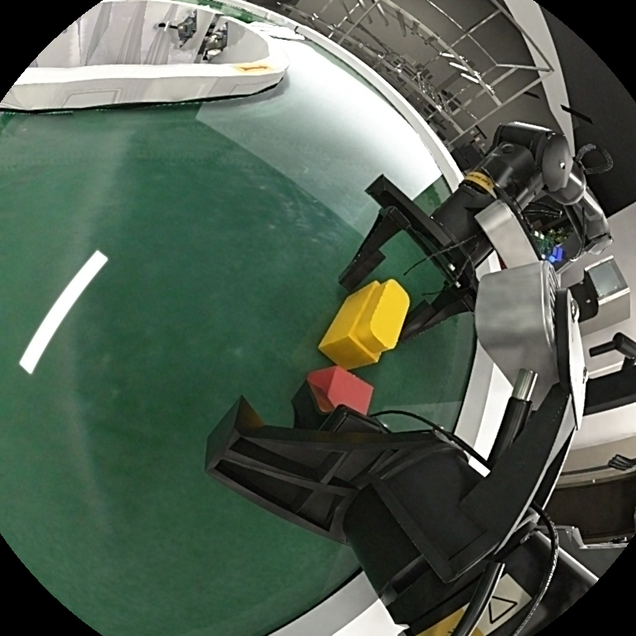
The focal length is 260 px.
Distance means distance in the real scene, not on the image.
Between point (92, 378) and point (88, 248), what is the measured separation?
0.090 meters

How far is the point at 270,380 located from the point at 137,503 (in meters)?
0.125

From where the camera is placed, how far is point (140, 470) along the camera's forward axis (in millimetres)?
112

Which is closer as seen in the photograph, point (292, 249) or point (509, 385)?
point (292, 249)

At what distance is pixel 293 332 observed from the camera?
20.2 centimetres

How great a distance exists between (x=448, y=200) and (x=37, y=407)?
32.0 cm

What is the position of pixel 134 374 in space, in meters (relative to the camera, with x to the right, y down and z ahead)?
(-0.110, 0.034, 0.130)

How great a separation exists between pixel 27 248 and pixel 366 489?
0.248m

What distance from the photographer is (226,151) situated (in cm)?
22.4

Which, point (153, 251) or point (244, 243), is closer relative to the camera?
point (153, 251)

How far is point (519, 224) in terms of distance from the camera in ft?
0.375

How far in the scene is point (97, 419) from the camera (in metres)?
0.108

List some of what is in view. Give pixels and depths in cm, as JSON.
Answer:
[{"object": "yellow block", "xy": [365, 328], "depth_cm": 17.3}]

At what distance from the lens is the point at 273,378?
0.596 ft

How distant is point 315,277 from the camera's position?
0.763 feet

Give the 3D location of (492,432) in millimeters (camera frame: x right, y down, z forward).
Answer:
(220, 145, 262)

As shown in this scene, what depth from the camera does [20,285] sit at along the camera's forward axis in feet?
0.305

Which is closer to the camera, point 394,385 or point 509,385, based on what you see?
point 394,385
